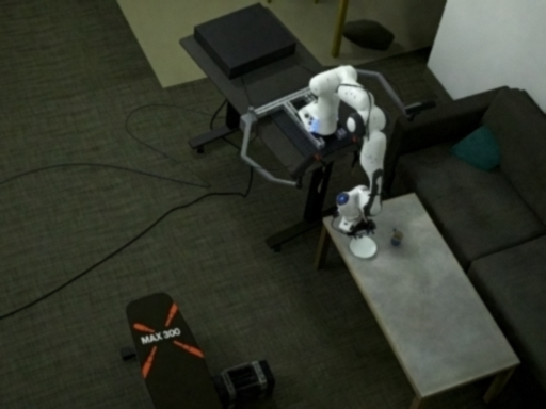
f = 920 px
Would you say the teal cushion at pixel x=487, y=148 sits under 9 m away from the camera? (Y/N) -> Y.
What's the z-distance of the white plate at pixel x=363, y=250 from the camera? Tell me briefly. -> The white plate at pixel x=363, y=250 sits about 4.80 m away.
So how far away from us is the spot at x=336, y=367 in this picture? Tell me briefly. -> The depth is 4.86 m.
